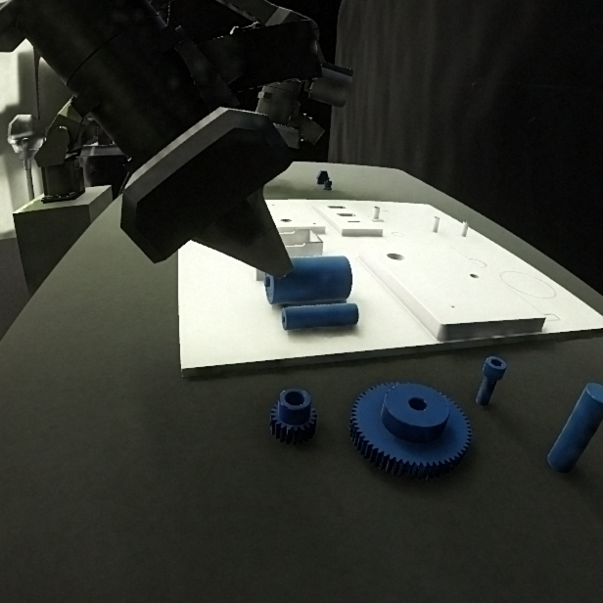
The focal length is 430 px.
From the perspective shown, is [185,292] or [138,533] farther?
[185,292]

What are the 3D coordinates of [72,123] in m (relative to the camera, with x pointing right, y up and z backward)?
(-0.354, 0.290, -0.569)

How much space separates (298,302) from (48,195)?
56.1 cm

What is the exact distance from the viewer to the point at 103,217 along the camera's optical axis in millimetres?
523

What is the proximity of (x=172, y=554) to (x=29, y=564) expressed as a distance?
0.061 meters

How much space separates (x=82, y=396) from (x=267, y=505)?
0.125m

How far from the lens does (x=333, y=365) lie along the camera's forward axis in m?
0.256

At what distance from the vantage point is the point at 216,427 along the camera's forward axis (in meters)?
0.202

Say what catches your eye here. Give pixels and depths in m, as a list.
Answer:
- thick blue cylinder (335,286): 0.302 m
- thin long blue rod (308,316): 0.272 m

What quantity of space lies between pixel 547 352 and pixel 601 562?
7.23 inches

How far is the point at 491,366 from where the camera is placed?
0.216 metres

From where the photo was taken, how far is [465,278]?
34.9 centimetres

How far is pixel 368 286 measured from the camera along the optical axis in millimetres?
349

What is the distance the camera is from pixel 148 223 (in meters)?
0.133

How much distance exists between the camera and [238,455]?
0.186 meters

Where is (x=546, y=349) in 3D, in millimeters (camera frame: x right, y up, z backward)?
(191, -33, -293)

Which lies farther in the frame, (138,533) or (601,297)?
(601,297)

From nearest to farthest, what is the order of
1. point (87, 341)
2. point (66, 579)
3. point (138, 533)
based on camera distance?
point (66, 579) < point (138, 533) < point (87, 341)
